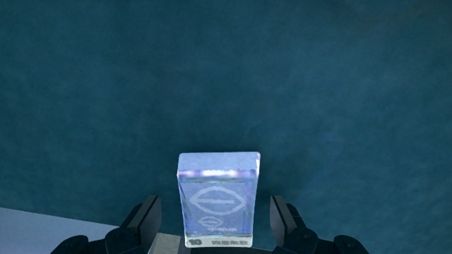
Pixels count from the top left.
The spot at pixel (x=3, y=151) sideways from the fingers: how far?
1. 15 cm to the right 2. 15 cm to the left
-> 2
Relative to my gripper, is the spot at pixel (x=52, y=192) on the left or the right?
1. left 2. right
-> 1
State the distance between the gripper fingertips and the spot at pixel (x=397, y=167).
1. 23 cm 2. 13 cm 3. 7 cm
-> 2
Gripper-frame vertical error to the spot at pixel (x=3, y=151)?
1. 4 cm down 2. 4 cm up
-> 2
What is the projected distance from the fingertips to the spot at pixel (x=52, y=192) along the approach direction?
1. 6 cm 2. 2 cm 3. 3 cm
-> 2
